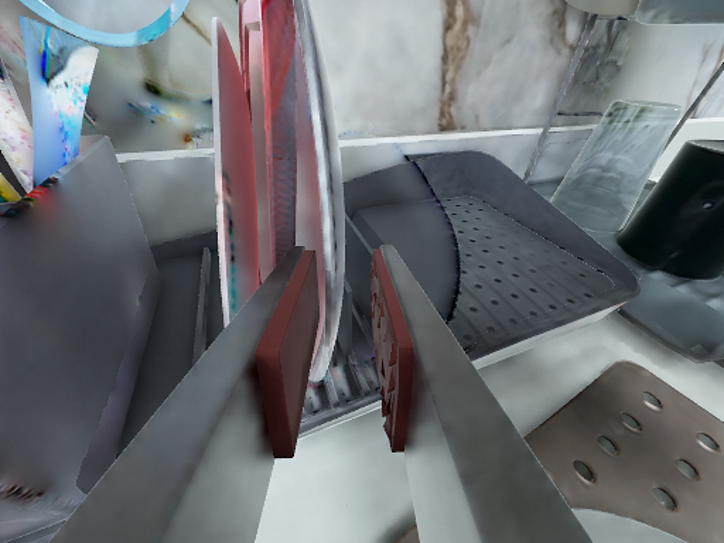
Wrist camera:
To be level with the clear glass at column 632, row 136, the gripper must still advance 0.228 m.
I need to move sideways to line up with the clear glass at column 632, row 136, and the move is 0.292 m to the right.
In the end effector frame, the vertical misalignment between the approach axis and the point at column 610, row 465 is 0.125 m down.
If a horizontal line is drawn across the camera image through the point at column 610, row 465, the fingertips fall above it.
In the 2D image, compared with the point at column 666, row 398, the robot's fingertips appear higher.
